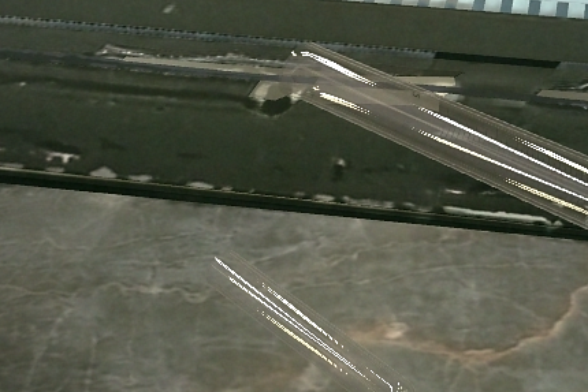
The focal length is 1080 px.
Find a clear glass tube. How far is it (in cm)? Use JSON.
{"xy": [376, 383], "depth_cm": 27.6}
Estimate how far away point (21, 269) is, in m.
0.324
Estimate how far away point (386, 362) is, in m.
0.295
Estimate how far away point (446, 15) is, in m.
0.417
